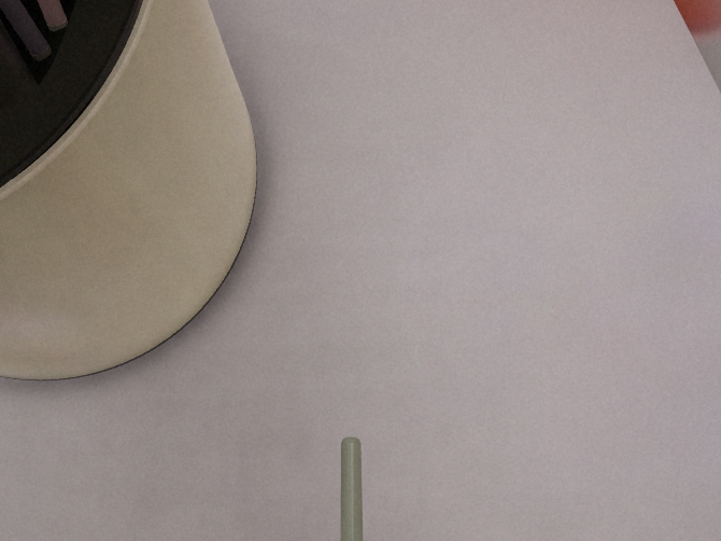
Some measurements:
In this photo, of pixel [525, 250] and pixel [209, 221], the more distant one is pixel [525, 250].
Pixel [267, 362] lies at roughly 39.1 centimetres from the camera.
Measured in 3D, the distance from pixel [593, 259] to pixel [525, 250] is 2.6 centimetres.
A straight line from pixel [65, 428] to pixel [524, 171] would be 20.2 centimetres long.
